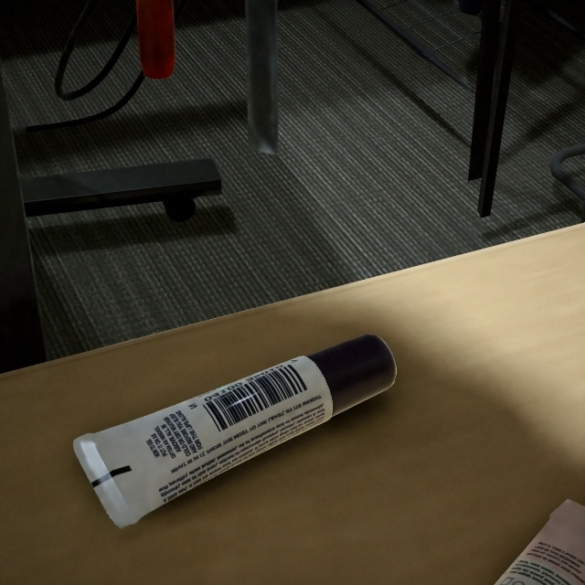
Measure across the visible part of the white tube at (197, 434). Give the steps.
Physical span ~ 6.3 cm
Edge pixels: (93, 487), (321, 373)
Span in the image = sqrt((321 - 93)**2 + (487 - 373)**2) = 255 px
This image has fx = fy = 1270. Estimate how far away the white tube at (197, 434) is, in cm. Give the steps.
Distance from the camera = focal length * physical span / span in the image = 1270 * 6.3 / 255 = 31.4 cm
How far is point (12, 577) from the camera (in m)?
0.29
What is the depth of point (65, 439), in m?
0.33
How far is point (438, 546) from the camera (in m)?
0.29
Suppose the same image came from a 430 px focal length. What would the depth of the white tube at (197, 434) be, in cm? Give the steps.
Distance from the camera = focal length * physical span / span in the image = 430 * 6.3 / 255 = 10.6 cm
